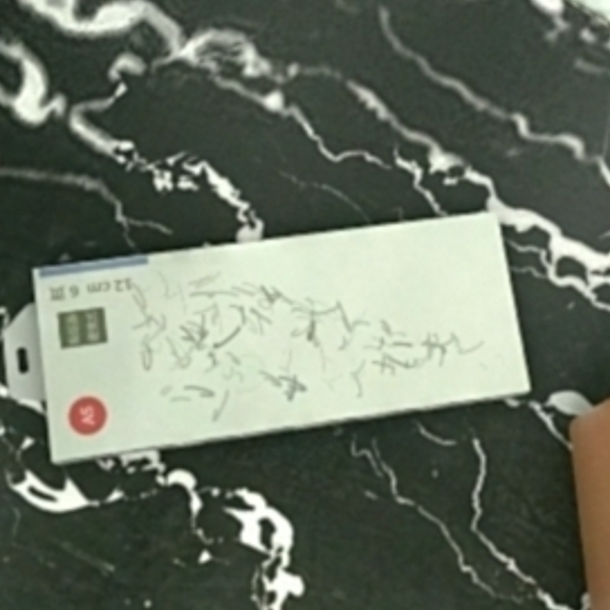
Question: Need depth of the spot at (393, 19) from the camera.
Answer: approximately 51.3 cm

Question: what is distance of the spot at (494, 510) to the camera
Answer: approximately 47.2 cm

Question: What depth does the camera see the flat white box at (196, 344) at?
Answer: approximately 46.8 cm

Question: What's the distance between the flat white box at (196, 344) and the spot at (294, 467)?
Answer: approximately 5.8 cm

